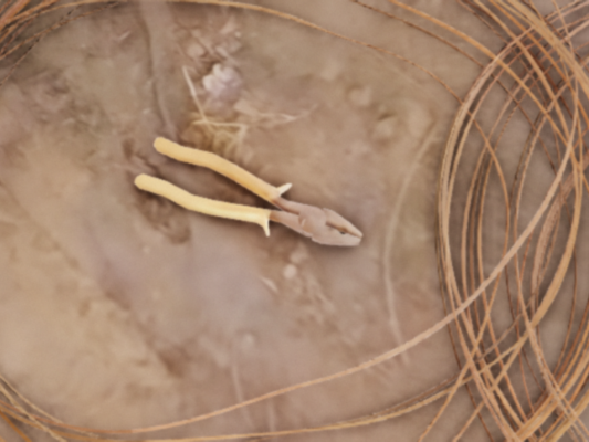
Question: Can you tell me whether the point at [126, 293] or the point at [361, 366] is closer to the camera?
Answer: I'd say the point at [361, 366].

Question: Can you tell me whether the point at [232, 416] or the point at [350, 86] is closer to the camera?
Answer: I'd say the point at [232, 416].

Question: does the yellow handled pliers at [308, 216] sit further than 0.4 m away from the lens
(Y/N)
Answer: Y

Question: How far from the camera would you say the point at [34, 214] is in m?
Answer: Roughly 0.629 m from the viewpoint.

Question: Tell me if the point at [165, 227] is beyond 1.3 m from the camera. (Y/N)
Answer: N

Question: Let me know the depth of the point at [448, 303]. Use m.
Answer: Looks like 0.619 m.

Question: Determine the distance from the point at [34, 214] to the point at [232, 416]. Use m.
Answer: Around 0.235 m, point to point.

